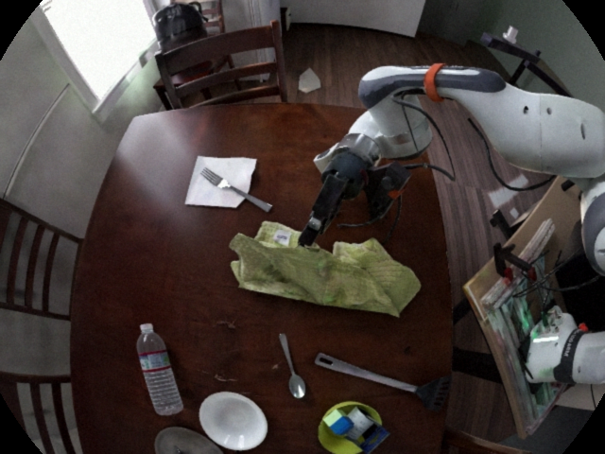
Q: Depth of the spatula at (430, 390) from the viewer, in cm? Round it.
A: 33 centimetres
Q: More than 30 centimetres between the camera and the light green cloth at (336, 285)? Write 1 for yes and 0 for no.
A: 1
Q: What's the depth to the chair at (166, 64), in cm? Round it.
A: 55 centimetres
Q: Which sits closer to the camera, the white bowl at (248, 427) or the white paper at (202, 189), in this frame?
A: the white bowl
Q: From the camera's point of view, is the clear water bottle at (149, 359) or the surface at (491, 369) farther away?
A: the surface at (491, 369)
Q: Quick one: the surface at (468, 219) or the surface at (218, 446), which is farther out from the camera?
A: the surface at (468, 219)
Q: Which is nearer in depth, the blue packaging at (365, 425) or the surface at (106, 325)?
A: the blue packaging at (365, 425)
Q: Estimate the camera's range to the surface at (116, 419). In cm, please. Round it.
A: 32 centimetres
